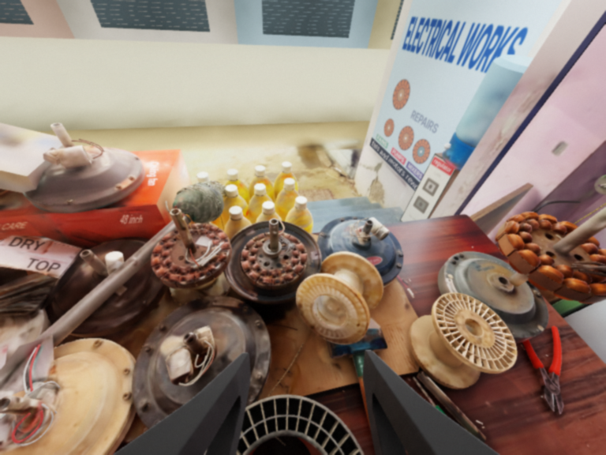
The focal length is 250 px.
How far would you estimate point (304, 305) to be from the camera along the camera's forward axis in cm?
40.8

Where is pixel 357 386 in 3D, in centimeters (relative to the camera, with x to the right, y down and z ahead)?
(9.0, 26.0, 40.4)

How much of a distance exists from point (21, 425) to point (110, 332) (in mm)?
132

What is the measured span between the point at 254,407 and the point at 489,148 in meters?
1.350

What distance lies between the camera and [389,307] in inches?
19.36

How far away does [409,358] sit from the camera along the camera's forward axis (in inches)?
16.97

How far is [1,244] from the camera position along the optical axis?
384 mm

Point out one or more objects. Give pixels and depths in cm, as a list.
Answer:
- copper wound stator (538, 244): 30.6 cm
- red handled cutting pliers (547, 382): 41.9 cm
- green headed pole (117, 281): 39.4 cm
- cream plastic spool (331, 298): 41.0 cm

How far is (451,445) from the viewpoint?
50 millimetres

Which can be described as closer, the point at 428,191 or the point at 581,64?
the point at 581,64

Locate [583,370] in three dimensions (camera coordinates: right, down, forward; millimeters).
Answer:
(509, 259, 447)

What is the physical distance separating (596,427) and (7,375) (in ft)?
2.783

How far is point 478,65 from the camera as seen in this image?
56.28 inches

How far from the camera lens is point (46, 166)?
0.423 metres

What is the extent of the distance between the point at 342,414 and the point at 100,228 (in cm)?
54.7

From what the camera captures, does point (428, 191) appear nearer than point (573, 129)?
No

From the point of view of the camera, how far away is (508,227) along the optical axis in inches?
12.37

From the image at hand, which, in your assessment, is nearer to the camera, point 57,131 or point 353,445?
point 353,445
